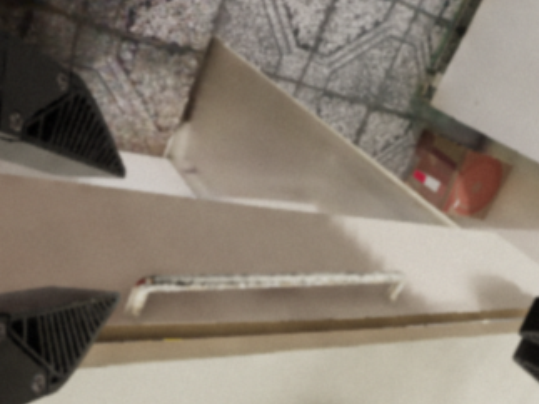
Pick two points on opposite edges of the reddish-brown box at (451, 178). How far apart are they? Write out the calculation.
Actual span ≈ 33.3 cm
Endpoints: (412, 162), (497, 197)
Span in pixels = sqrt((497 - 412)^2 + (197 - 162)^2) = 92 px
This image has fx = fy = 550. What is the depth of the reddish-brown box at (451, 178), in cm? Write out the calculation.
Distance from the camera = focal length * actual span / span in pixels = 550 * 33.3 / 92 = 199.1 cm
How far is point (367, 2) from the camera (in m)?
1.549
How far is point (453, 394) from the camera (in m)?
0.495
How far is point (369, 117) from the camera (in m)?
1.783
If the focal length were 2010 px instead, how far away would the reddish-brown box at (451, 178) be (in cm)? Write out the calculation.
Distance from the camera = focal length * actual span / span in pixels = 2010 * 33.3 / 92 = 727.5 cm
